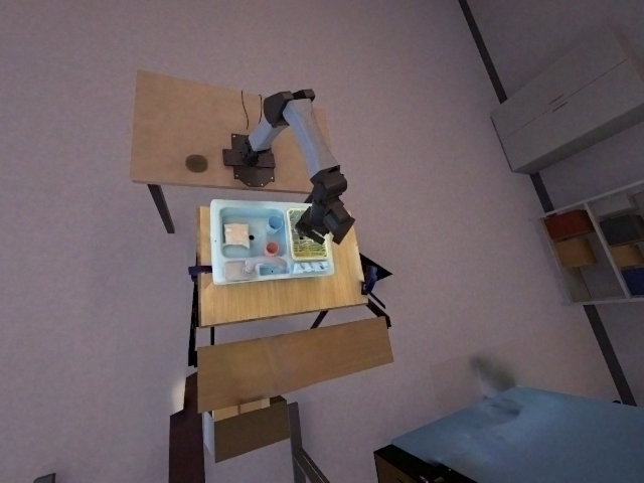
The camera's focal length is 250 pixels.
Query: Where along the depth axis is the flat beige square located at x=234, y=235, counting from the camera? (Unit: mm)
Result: 820 millimeters
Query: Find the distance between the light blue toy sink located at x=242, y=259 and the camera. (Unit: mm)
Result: 767 millimeters
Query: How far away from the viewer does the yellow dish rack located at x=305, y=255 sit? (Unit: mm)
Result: 889 millimeters
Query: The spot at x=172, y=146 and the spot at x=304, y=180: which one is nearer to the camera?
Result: the spot at x=172, y=146
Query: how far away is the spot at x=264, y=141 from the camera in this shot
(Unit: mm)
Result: 810 millimeters
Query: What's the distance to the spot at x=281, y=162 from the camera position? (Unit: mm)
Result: 1077 millimeters
